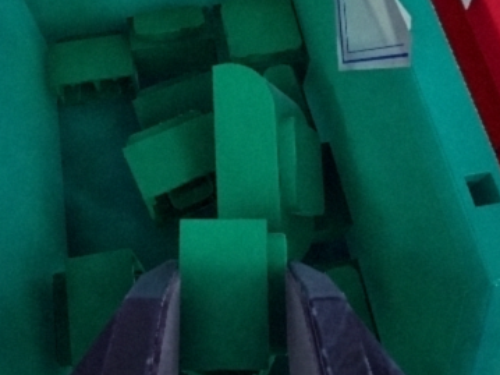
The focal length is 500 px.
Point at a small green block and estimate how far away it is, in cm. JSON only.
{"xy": [250, 283], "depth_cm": 10.4}
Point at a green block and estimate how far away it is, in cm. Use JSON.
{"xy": [74, 66], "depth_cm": 18.4}
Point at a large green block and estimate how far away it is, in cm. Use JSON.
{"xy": [282, 170], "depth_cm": 13.5}
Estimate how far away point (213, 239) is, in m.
0.106
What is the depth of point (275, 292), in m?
0.106
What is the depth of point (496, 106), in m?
0.131
